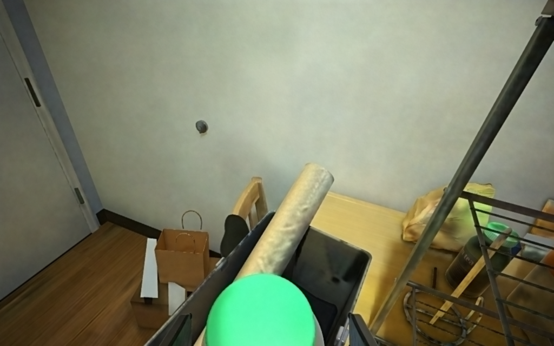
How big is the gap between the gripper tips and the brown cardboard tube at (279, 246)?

14.7 cm in a straight line.

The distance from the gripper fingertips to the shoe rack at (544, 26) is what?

The fingertips are 33.3 cm from the shoe rack at (544, 26).

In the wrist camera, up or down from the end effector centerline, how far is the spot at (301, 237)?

Estimate: 0.7 cm up.

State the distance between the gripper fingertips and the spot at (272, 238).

Something like 15.0 cm.

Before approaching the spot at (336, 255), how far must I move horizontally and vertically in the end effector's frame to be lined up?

The in-plane displacement from the gripper axis to the spot at (336, 255) amounts to 8.2 cm right and 2.3 cm down.

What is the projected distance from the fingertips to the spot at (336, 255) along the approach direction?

Estimated 18.7 cm.

